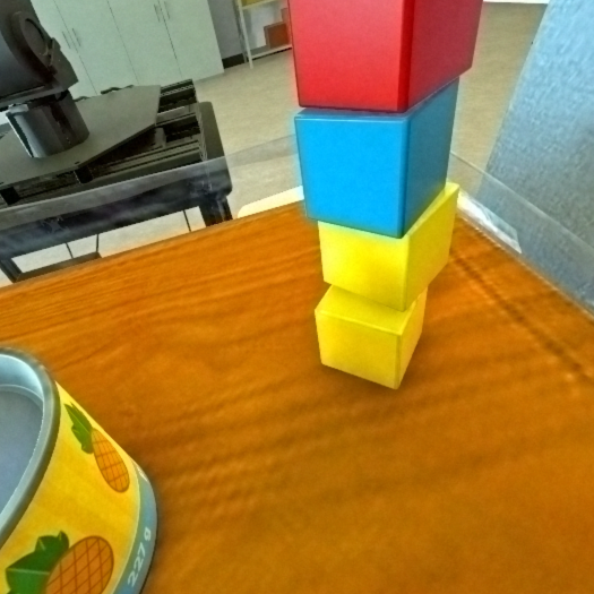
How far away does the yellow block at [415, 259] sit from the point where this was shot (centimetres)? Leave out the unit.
10.9
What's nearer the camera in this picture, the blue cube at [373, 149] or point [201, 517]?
blue cube at [373, 149]
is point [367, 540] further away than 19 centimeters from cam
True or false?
false
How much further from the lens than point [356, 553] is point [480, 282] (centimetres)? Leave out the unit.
6.7
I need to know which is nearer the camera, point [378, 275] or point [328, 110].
point [328, 110]
